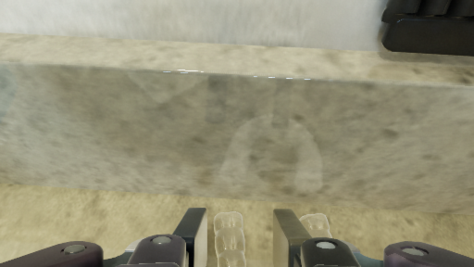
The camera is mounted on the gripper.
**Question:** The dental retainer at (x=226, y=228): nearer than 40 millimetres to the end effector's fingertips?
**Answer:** yes

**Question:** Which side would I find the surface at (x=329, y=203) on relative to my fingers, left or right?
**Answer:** right

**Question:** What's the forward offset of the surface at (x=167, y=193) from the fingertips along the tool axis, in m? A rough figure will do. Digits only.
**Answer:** 0.04

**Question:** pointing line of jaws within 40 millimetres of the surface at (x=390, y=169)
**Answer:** no

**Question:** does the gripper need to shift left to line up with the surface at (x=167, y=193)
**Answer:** yes

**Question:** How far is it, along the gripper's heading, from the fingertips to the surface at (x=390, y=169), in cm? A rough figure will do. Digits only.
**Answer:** 1

